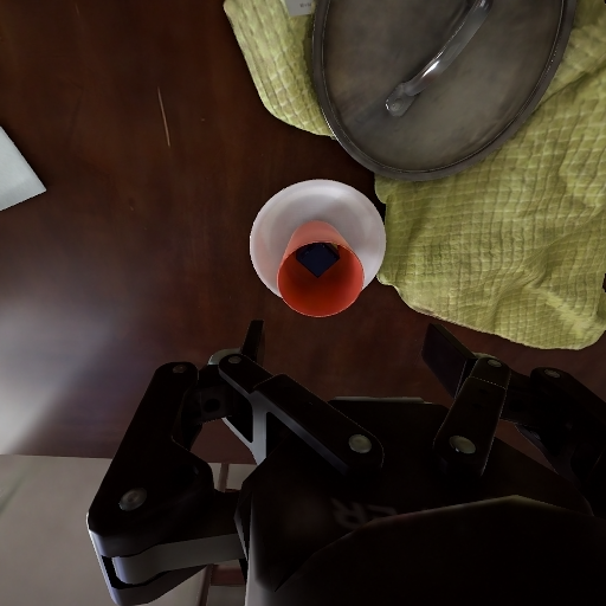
forward fingertip travel left to the orange cup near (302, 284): 14.7 cm
fingertips to pixel (580, 76) along approach axis: 12.3 cm
jaw tip to pixel (579, 303) distance: 34.7 cm
tool tip to pixel (541, 301): 33.7 cm
left-right and up-down from the gripper's centerline to pixel (580, 76): 20.2 cm to the right, 15.3 cm up
the orange cup left or right of hand: left
